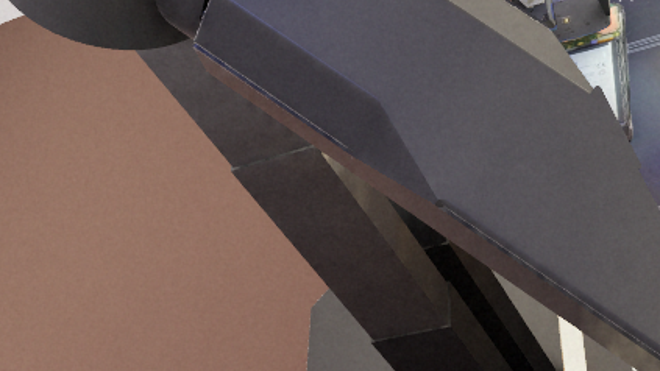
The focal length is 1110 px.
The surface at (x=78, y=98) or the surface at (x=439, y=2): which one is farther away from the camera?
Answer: the surface at (x=78, y=98)
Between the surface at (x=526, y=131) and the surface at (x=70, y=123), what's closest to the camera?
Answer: the surface at (x=526, y=131)
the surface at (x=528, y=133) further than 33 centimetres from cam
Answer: yes
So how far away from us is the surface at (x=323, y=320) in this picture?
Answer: 156 centimetres
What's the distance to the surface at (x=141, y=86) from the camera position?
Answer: 256 centimetres
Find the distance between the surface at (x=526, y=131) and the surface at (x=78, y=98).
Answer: 231 centimetres
